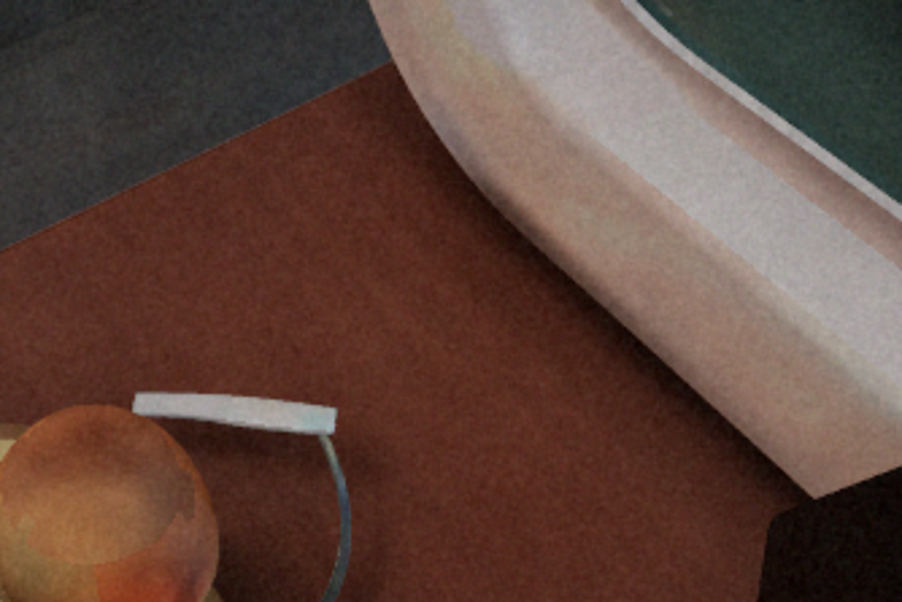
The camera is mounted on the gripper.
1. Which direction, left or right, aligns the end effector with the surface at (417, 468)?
To bring the tool in line with the surface at (417, 468), nudge it right.
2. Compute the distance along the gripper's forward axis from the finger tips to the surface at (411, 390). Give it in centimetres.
Moving straight along its axis, the tool tip reaches the level of the surface at (411, 390) after 4 cm.
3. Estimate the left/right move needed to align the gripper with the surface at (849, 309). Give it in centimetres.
The lateral offset of the surface at (849, 309) from the gripper fingertips is 5 cm right.
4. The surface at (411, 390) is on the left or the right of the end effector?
For alignment with the surface at (411, 390), the direction of travel is right.
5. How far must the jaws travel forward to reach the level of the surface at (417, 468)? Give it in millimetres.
Along where the gripper points, the separation between its tips and the surface at (417, 468) is 37 mm.
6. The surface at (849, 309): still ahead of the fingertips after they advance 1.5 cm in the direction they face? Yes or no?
yes
